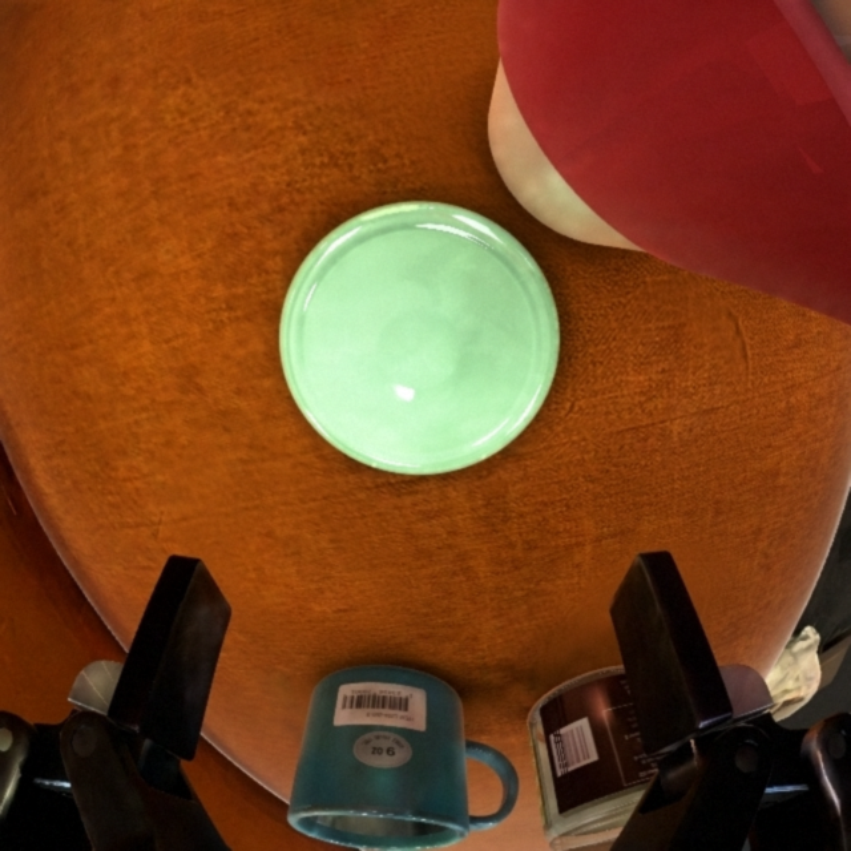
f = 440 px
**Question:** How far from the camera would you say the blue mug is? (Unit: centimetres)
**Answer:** 15 cm

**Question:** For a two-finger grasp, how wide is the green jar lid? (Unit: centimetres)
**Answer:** 8 cm

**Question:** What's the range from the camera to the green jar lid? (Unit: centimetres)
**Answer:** 13 cm

